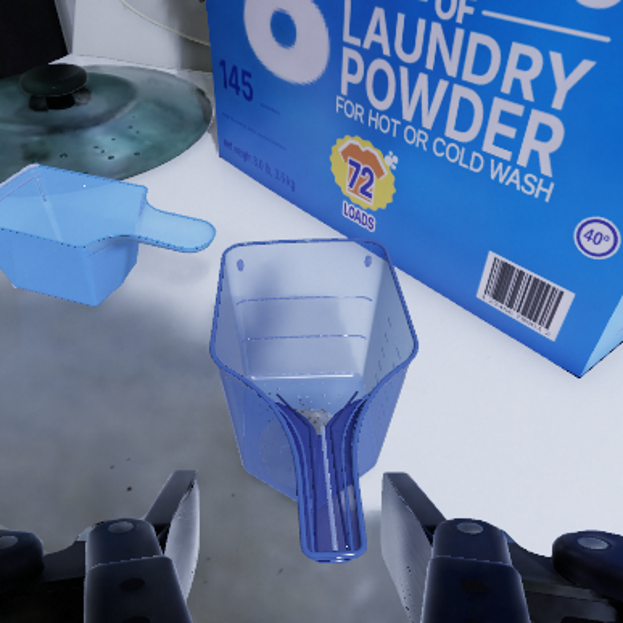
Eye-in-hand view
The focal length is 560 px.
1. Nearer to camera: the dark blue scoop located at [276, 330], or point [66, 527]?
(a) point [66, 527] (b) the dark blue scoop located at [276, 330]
(a) point [66, 527]
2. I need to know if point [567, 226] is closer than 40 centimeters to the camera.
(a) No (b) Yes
(b) Yes
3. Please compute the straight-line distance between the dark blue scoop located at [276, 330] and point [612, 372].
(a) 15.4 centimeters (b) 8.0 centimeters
(a) 15.4 centimeters
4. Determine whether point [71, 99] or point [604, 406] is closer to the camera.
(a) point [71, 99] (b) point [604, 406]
(b) point [604, 406]
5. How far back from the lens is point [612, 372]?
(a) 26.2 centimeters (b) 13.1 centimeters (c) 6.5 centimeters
(a) 26.2 centimeters
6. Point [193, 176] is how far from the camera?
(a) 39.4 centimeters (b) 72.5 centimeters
(a) 39.4 centimeters
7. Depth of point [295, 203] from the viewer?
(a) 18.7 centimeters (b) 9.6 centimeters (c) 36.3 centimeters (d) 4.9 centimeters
(c) 36.3 centimeters
